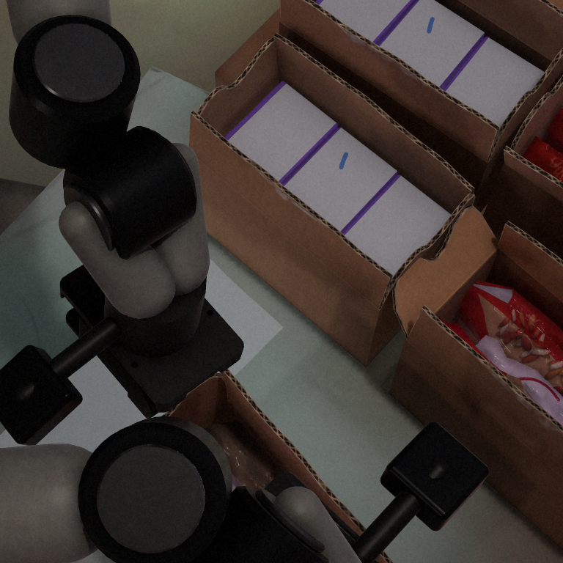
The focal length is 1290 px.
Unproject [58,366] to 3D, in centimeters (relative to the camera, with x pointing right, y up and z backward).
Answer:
(-12.5, -4.8, -72.1)

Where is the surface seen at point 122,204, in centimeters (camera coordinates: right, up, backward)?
(-8.1, 3.9, -65.6)

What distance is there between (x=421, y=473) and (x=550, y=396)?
330 mm

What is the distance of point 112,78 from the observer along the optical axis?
25.49 inches

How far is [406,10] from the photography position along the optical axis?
3.381ft

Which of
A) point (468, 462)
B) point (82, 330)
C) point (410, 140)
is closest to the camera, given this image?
point (468, 462)

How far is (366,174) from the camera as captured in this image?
101.3cm

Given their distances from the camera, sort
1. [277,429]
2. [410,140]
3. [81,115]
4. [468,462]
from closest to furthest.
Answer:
[81,115] < [468,462] < [277,429] < [410,140]

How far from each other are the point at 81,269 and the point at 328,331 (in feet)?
1.198

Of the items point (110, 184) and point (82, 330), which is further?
point (82, 330)

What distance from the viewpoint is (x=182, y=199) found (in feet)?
2.218

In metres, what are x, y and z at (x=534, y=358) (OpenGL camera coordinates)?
(0.194, -0.059, -0.987)

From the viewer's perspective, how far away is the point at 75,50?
2.127 ft

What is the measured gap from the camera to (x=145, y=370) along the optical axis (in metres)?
0.747

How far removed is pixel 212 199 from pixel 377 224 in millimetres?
145

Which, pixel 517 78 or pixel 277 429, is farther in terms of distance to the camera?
pixel 517 78

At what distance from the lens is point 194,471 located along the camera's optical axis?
0.546 m

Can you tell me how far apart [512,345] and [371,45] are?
257mm

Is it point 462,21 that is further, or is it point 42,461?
point 462,21

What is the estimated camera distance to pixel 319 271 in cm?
99.5

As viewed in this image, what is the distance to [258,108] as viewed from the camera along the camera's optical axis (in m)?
1.033

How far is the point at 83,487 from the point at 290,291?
0.551 meters

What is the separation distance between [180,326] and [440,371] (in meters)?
0.282
